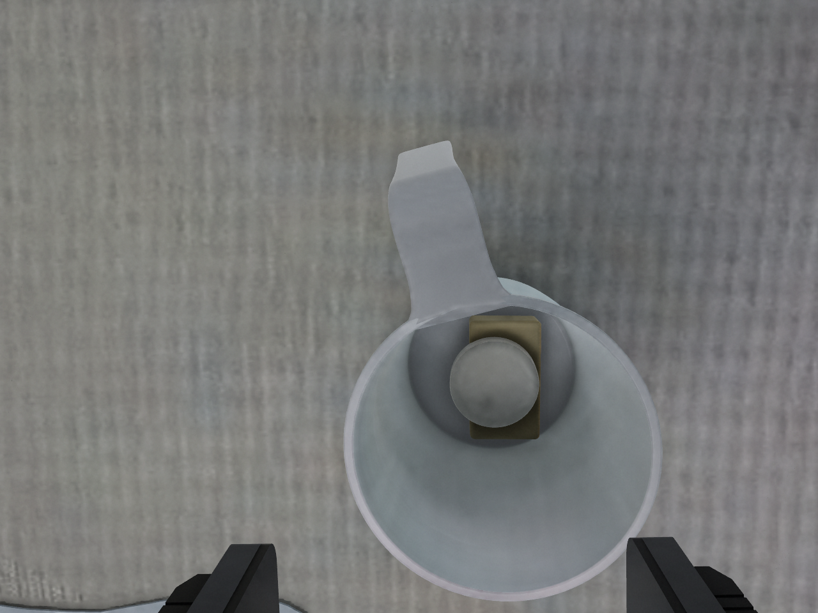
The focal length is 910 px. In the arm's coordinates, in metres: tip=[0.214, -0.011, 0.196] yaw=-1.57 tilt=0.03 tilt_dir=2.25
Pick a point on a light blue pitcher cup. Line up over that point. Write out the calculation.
Light blue pitcher cup: pixel (573, 481)
Where the gripper would land: (459, 383)
Gap right in the picture ≈ 0.034 m
Gap up in the picture ≈ -0.023 m
Picture right, in the arm's axes = (cos(yaw), sin(yaw)) = (cos(-1.57), sin(-1.57)) = (0.001, -1.000)
Picture up, in the arm's axes = (-sin(yaw), cos(yaw)) = (1.000, 0.001)
Move = gap right × picture right + gap up × picture up = 0.034 × (0.001, -1.000) + (-0.023) × (1.000, 0.001) = (-0.023, -0.034) m
New position = tip + move = (0.214, -0.011) + (-0.023, -0.034) = (0.191, -0.045) m
Length of the move = √((-0.023)² + (-0.034)²) = 0.041 m
Lined up before the move (within 0.02 m)? 0.041 ≥ 0.02, so no
